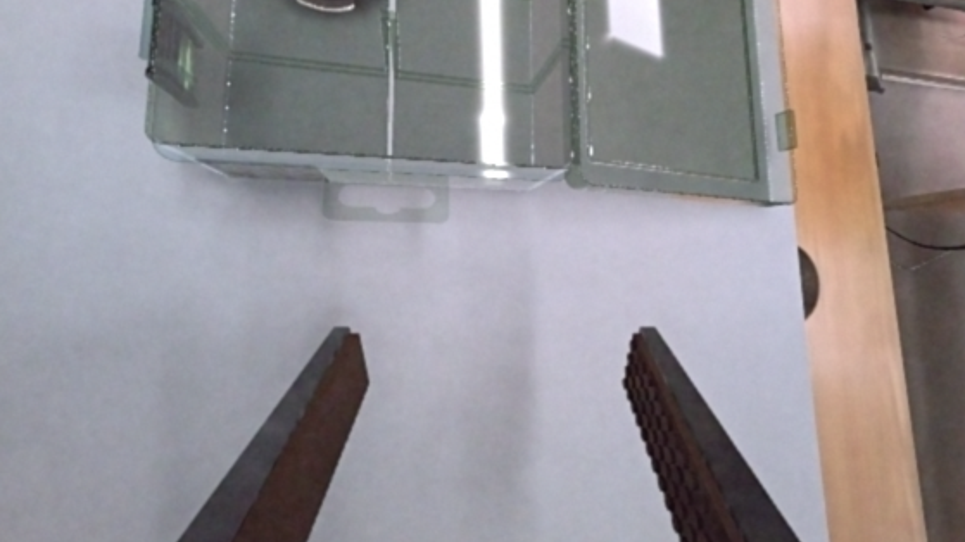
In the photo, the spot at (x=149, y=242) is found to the left of the gripper.
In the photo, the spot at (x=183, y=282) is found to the left of the gripper.
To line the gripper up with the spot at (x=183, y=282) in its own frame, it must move 0.4 centimetres up.
